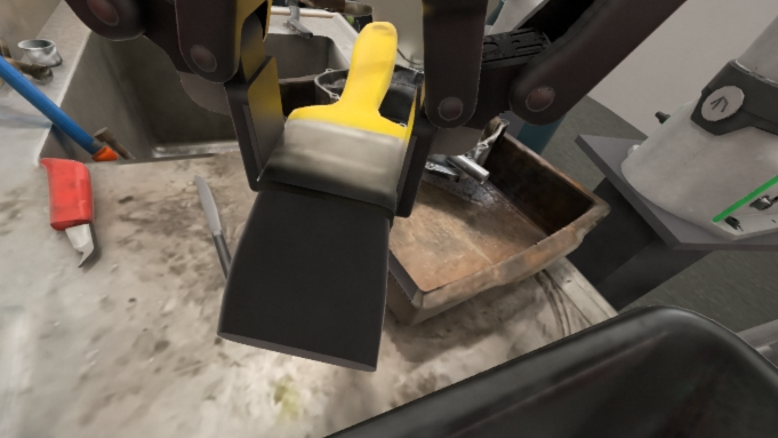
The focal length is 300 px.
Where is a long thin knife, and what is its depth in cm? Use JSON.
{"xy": [217, 238], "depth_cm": 31.7}
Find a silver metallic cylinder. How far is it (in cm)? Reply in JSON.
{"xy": [50, 54], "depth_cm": 48.4}
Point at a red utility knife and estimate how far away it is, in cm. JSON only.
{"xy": [64, 181], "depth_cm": 32.7}
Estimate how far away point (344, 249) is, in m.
0.081
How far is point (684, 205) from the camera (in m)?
0.365
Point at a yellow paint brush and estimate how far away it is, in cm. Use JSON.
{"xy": [323, 293], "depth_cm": 7.4}
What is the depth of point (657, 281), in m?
0.518
